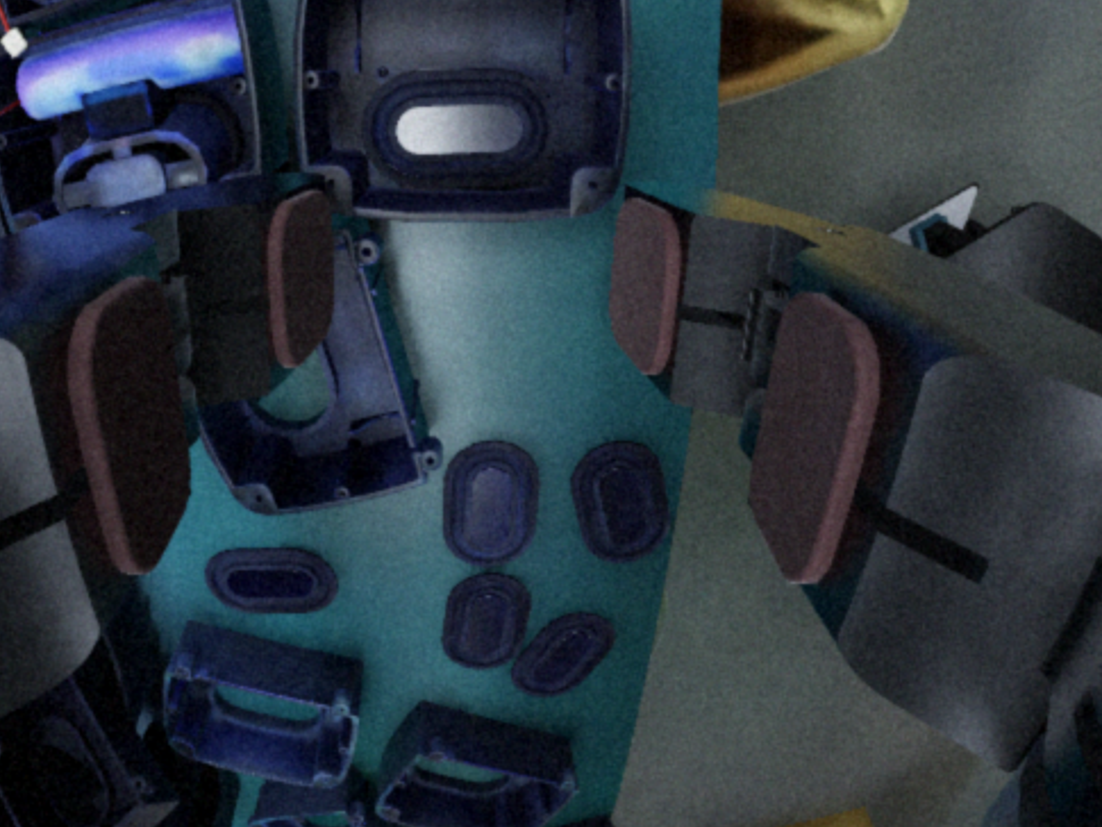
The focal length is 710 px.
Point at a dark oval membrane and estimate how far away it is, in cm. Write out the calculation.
Position in the image: (603, 487)
Endpoints: (577, 511), (665, 490)
Span in pixels = √((665 − 577)² + (511 − 490)²) = 90 px
True span ≈ 3.1 cm
Depth = focal length × true span / span in pixels = 710 × 3.1 / 90 = 24.5 cm
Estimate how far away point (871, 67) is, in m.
0.83
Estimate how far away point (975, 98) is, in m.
0.85
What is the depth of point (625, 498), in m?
0.23
